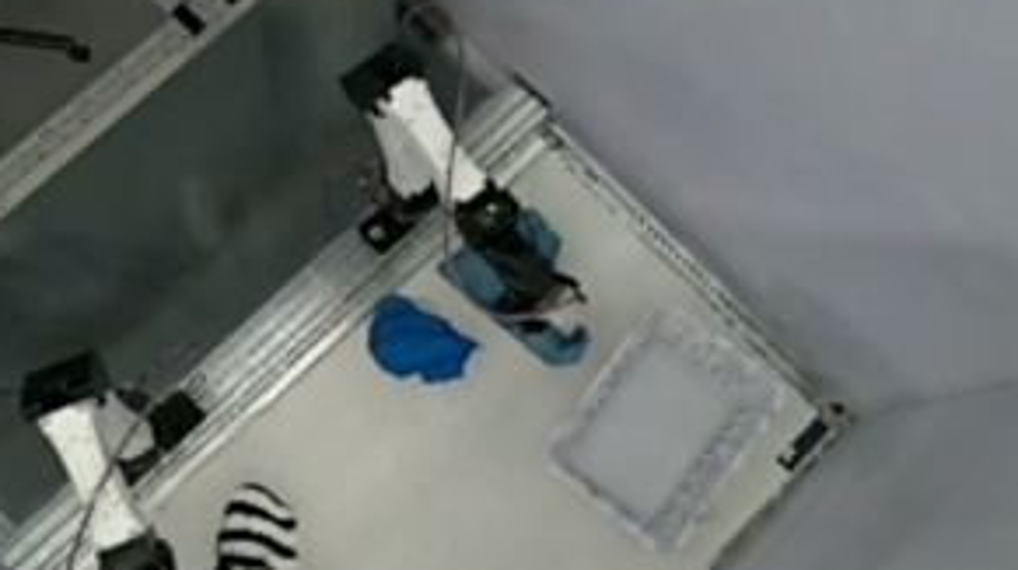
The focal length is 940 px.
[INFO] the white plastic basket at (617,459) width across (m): 0.27
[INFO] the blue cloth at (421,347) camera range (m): 1.53
